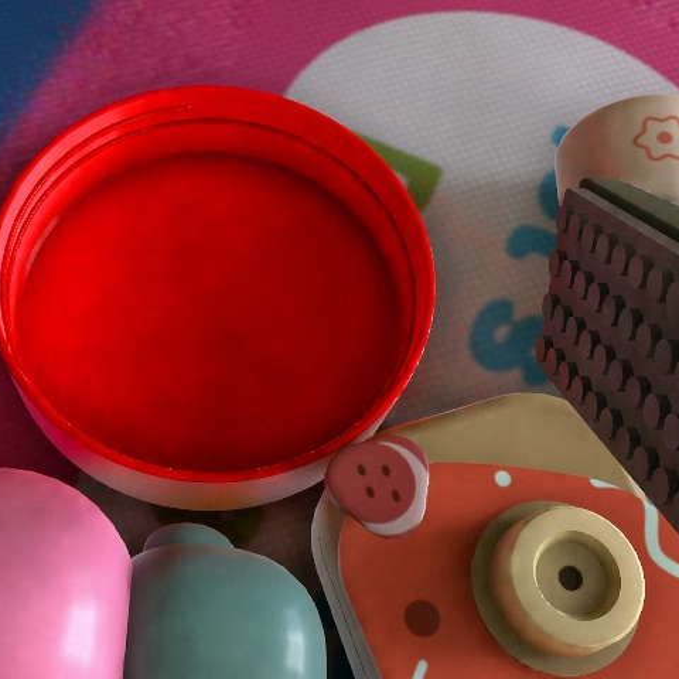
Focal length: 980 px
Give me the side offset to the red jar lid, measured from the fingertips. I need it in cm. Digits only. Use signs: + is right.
0.5
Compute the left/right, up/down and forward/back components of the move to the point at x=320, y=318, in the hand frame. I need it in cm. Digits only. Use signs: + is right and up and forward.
[1.8, -2.0, 2.8]
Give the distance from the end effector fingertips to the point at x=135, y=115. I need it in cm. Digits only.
4.2
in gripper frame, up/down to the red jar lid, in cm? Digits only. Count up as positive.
-2.6
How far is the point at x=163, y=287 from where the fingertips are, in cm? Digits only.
3.6
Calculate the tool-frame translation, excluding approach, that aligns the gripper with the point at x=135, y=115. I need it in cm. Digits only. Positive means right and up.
[-1.1, 1.0]
